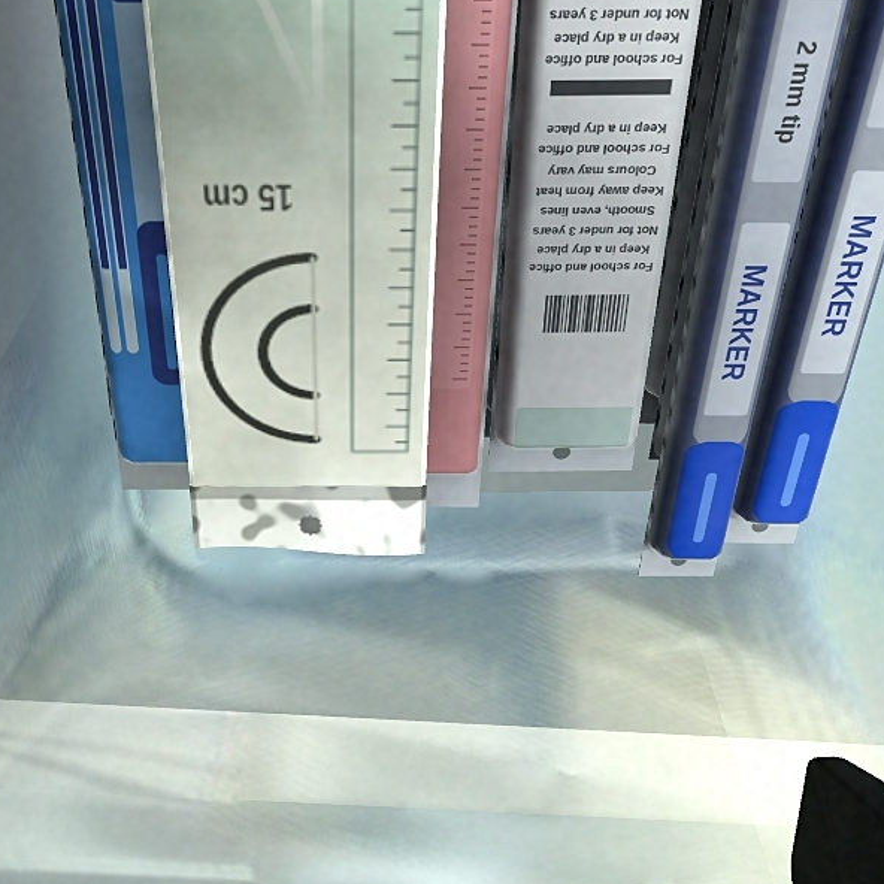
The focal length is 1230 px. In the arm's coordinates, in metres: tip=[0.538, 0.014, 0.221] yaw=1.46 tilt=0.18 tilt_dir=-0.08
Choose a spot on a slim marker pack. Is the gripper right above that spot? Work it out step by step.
Slim marker pack: at (696, 490)
Where the gripper would land: (353, 92)
Error right in the image: about 0.098 m
Error up in the image: about -0.126 m
Image right, in the arm's axes = (cos(yaw), sin(yaw)) = (cos(1.46), sin(1.46)) = (0.111, 0.994)
Image up, in the arm's axes = (-sin(yaw), cos(yaw)) = (-0.994, 0.111)
Move = error right * image right + error up * image up = 0.098 * (0.111, 0.994) + (-0.126) * (-0.994, 0.111) = (0.136, 0.083) m
New position = tip + move = (0.538, 0.014) + (0.136, 0.083) = (0.674, 0.097) m
Length of the move = sqrt(0.136^2 + 0.083^2) = 0.159 m
Lined up (within 0.02 m)? 0.159 >= 0.02, so no
